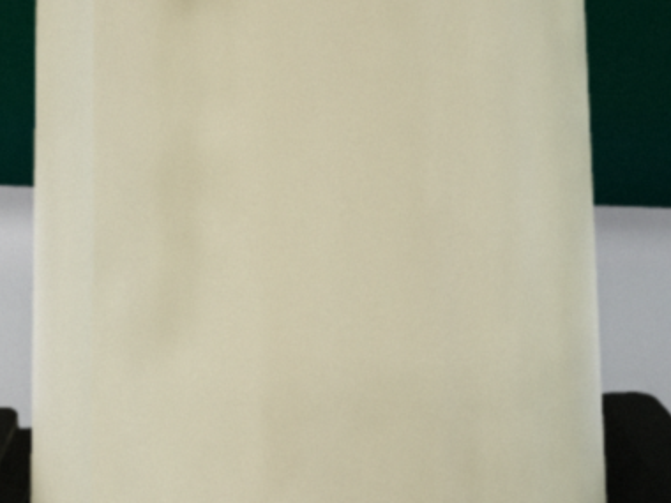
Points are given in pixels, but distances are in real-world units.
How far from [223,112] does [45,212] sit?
0.012 m

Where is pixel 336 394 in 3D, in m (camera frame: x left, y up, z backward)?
(0.000, -0.006, -0.045)

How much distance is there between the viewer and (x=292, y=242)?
0.046 m

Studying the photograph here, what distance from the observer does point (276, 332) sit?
45 mm

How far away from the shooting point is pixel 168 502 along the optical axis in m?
0.045

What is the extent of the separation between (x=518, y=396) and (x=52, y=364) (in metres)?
0.021

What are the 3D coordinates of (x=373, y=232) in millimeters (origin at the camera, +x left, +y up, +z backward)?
(-2, 1, -46)

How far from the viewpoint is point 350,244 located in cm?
4.6

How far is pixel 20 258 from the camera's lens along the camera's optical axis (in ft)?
0.469

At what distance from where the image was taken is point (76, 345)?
0.049m

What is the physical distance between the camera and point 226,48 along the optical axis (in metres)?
0.047

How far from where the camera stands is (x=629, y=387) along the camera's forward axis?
0.478ft

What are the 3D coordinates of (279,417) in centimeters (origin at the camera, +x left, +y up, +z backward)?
(0.2, -0.7, -4.5)

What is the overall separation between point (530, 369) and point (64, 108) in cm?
2.4

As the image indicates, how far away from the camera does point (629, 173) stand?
152mm
